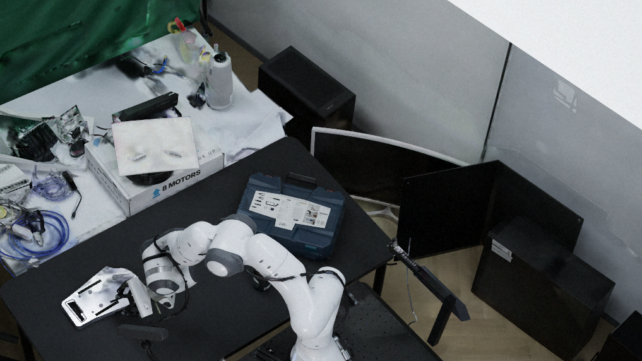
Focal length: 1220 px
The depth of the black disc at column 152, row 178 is 4.50 metres.
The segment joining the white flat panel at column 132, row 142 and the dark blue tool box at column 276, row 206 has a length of 0.58 metres.
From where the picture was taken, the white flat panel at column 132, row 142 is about 4.52 metres away.
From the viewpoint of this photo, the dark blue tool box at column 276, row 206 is 4.51 metres away.
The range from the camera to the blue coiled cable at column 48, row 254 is 4.42 metres.
